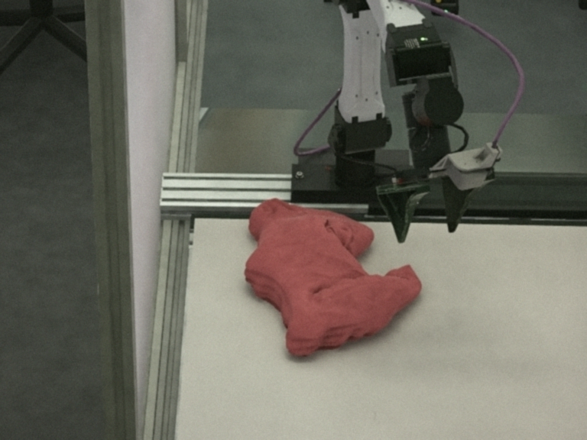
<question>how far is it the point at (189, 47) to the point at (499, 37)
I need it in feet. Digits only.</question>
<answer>1.8</answer>
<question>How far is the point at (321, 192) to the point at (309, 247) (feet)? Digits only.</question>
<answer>0.7</answer>
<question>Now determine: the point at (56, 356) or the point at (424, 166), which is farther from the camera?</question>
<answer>point at (56, 356)</answer>
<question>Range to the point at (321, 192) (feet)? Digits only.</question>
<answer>11.7</answer>
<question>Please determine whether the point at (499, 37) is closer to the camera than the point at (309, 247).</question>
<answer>No.</answer>
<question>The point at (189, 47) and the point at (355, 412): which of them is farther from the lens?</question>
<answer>point at (189, 47)</answer>
